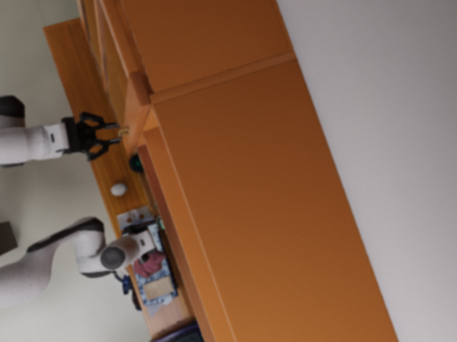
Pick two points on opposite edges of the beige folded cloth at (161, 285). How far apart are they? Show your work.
Actual size ≈ 10.3 cm
Endpoints: (145, 292), (171, 282)
Size in pixels = √((171 − 145)² + (292 − 282)²) = 28 px
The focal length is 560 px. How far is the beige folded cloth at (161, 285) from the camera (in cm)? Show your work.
Depth = focal length × actual size ÷ size in pixels = 560 × 10.3 ÷ 28 = 206.0 cm
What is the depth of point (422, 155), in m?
0.768
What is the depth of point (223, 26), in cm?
104.3
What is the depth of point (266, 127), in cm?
104.2
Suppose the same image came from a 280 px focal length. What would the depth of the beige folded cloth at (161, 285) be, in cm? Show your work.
Depth = focal length × actual size ÷ size in pixels = 280 × 10.3 ÷ 28 = 103.0 cm
